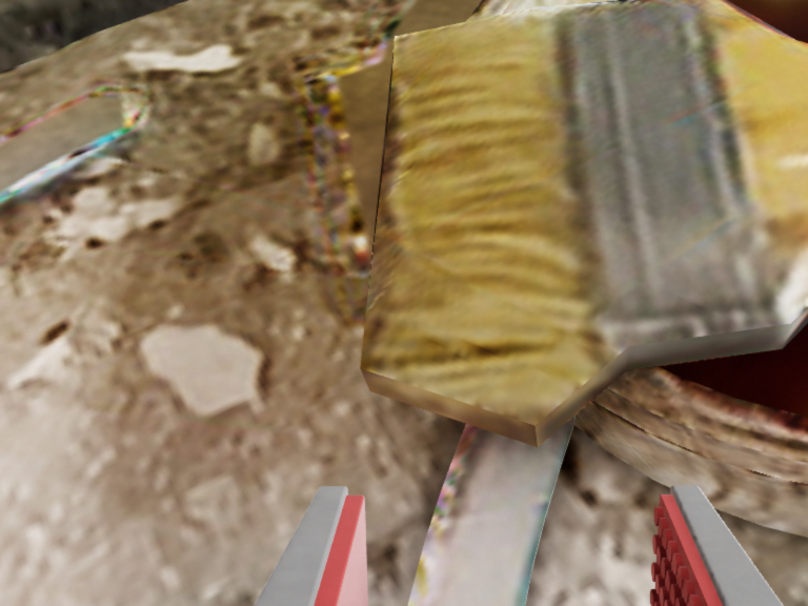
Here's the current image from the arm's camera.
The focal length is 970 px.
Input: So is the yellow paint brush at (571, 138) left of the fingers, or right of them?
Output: Right.
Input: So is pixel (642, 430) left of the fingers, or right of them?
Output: Right.
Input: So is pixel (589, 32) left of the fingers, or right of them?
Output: Right.
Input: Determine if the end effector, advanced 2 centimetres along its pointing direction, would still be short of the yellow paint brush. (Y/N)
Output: Y.
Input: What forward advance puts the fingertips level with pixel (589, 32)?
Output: 8 centimetres.
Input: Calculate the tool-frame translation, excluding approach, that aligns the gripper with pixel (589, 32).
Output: Right: 2 centimetres, up: 9 centimetres.
